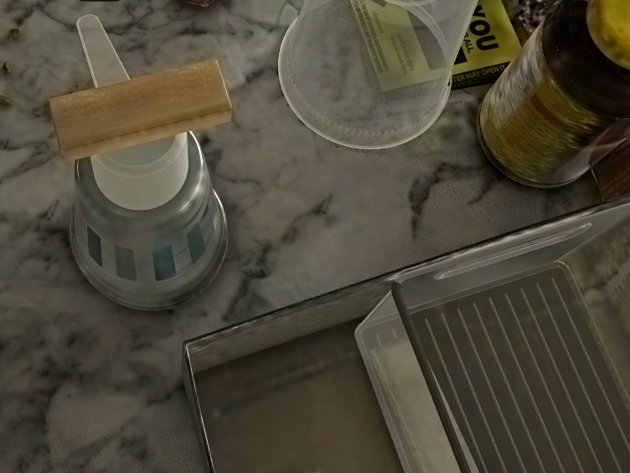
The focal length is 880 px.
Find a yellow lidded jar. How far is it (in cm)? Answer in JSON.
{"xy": [558, 83], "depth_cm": 46.2}
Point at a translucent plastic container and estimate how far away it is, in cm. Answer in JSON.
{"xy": [418, 7], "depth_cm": 45.0}
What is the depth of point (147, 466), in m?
0.496
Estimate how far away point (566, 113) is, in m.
0.473
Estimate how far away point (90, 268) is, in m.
0.514
